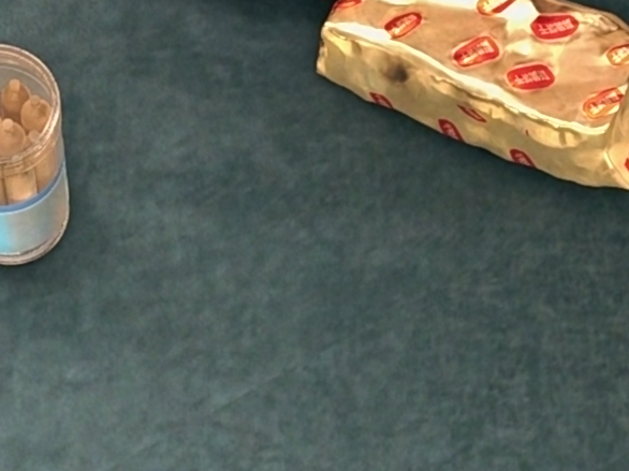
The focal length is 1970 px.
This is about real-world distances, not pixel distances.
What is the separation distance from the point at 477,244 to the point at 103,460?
20.0 cm

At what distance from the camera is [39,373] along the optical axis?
87.4cm

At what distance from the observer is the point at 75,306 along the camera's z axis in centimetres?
88.7

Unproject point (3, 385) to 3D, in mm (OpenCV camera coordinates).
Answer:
(-138, 67, 871)

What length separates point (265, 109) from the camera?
0.932m

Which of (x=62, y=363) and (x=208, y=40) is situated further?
(x=208, y=40)

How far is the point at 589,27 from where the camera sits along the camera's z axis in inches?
36.23

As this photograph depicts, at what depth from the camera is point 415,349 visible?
892mm

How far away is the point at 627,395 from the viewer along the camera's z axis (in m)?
0.892

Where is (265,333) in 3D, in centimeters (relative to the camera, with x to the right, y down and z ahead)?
(-2.2, 4.4, 89.0)

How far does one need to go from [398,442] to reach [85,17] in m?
0.255

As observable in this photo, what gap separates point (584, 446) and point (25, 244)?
26.5cm

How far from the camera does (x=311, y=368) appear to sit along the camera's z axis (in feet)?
2.904

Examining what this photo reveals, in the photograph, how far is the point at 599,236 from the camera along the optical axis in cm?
92.0

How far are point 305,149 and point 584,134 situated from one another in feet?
0.426

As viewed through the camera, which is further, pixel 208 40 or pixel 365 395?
pixel 208 40
